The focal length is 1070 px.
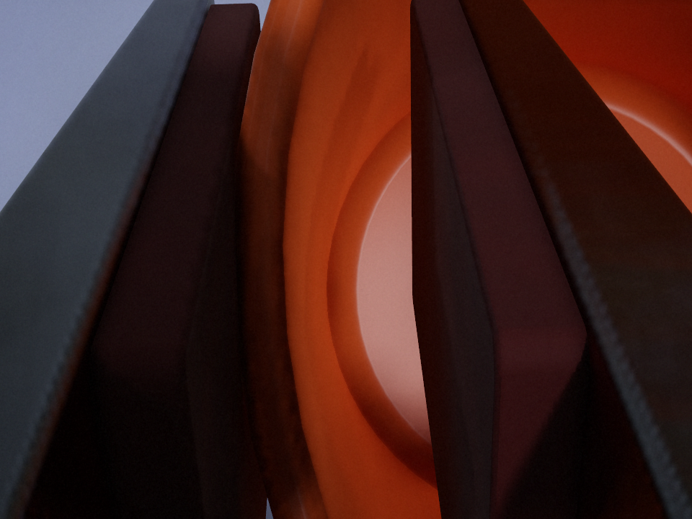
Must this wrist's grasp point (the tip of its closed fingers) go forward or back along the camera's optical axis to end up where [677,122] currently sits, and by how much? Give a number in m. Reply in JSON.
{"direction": "forward", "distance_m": 0.079}

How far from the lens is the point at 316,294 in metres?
0.101

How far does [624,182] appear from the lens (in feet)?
0.137

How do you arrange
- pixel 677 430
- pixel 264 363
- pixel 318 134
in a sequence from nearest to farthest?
pixel 677 430 < pixel 264 363 < pixel 318 134

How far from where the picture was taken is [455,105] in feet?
0.170

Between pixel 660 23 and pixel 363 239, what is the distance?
0.049 metres

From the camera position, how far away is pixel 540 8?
0.415 feet

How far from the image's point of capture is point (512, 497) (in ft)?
0.119

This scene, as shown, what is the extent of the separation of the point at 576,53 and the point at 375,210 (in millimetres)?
35

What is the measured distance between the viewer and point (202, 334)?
3.8 centimetres

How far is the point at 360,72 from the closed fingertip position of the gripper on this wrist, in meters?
0.015

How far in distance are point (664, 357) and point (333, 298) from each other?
0.118 meters

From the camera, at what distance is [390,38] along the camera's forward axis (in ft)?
0.307

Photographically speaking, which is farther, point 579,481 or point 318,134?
point 318,134

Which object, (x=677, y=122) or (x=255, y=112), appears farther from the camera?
(x=677, y=122)

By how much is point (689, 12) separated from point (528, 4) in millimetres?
20

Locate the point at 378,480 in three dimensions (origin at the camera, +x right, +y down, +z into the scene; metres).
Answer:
(0.003, 0.022, 0.104)

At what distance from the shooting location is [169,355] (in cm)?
3.4

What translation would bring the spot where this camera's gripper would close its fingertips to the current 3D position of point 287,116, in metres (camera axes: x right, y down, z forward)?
(-0.002, 0.000, -0.025)

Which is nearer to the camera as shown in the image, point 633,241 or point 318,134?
point 633,241

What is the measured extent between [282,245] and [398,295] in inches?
3.98

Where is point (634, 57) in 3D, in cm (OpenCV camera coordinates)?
(3.9, -2.8, 14.4)

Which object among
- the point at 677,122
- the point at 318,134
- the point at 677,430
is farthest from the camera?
the point at 677,122

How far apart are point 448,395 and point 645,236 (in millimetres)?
17

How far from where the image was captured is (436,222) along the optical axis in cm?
5.5

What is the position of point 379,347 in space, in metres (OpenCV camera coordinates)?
(0.005, 0.012, 0.151)
